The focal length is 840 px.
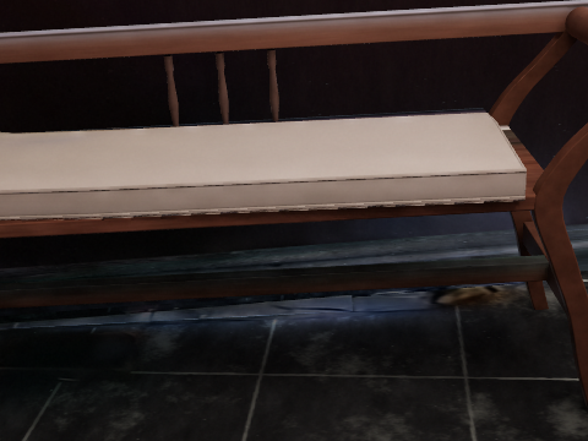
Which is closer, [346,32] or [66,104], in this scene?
[346,32]

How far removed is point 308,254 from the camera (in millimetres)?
2019

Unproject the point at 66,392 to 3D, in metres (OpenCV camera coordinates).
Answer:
(-0.445, 0.337, 1.640)

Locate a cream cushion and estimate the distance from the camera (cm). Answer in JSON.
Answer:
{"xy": [130, 185], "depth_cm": 131.3}

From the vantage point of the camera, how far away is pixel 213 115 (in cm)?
196.2

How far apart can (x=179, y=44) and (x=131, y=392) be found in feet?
2.224

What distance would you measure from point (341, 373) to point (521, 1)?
3.083 feet

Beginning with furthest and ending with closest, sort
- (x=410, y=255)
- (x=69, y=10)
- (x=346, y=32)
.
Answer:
(x=410, y=255) → (x=69, y=10) → (x=346, y=32)

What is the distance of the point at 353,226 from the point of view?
82.32 inches

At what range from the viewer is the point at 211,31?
5.207 feet

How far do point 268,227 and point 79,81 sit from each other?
1.865 feet

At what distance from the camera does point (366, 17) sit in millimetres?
1578

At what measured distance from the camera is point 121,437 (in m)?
1.501

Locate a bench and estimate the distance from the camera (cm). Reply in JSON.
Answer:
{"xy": [546, 248], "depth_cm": 135.9}

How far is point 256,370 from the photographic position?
1674 mm

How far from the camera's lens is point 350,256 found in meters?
1.985

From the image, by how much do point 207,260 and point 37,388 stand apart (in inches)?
20.76

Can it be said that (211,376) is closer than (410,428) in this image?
No

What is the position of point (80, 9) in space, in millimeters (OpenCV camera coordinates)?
(-473, -467, 1851)
